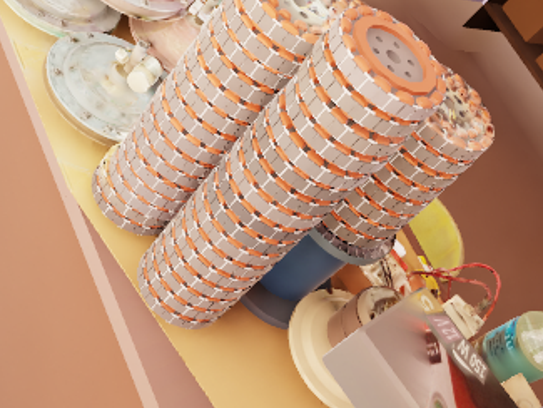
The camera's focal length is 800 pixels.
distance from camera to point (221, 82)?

About 0.818 m.

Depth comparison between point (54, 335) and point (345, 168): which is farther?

Point (54, 335).

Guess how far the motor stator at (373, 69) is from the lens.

About 0.682 m.

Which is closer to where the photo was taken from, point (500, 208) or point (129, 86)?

Point (129, 86).

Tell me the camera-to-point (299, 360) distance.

About 0.969 m.

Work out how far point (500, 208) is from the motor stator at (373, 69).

About 2.474 m.

